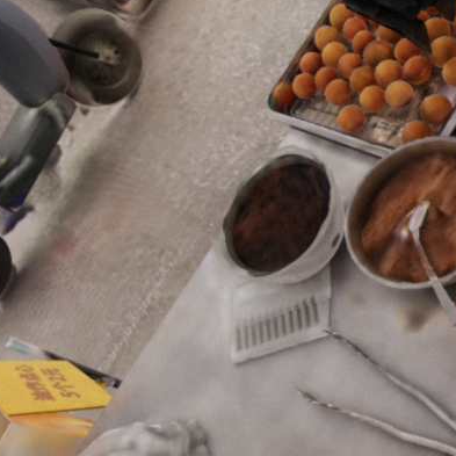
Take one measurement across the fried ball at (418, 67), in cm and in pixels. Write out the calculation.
Actual size ≈ 3.5 cm
Opposite edges: (407, 80), (426, 60)
Size in the image = √((426 - 407)² + (80 - 60)²) = 28 px
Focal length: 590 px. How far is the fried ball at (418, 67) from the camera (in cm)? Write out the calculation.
Distance from the camera = focal length × actual size / size in the image = 590 × 3.5 / 28 = 73.8 cm
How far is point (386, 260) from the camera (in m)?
0.654
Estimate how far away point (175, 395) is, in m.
0.825
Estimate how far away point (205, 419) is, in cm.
77.6
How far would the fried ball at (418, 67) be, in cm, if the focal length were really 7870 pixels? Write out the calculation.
Distance from the camera = focal length × actual size / size in the image = 7870 × 3.5 / 28 = 983.8 cm
